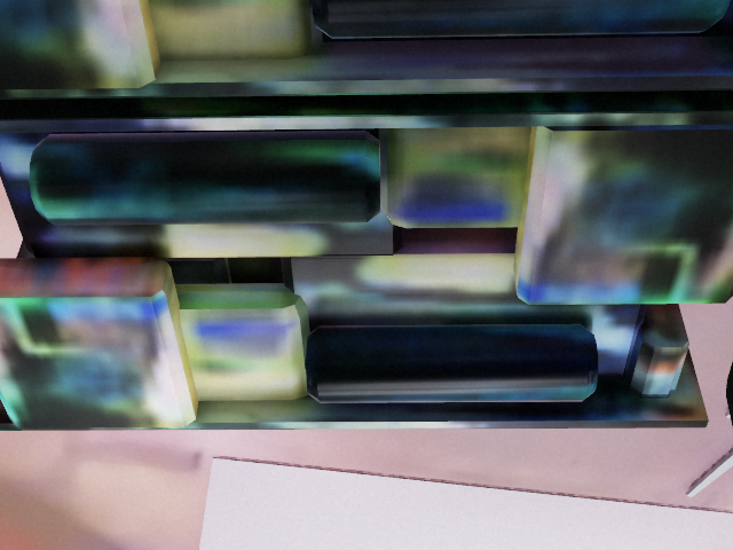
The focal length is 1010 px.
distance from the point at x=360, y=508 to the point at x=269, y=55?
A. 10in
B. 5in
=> A
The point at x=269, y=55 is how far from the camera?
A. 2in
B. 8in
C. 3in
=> C
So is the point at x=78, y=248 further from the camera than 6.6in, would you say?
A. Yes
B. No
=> B
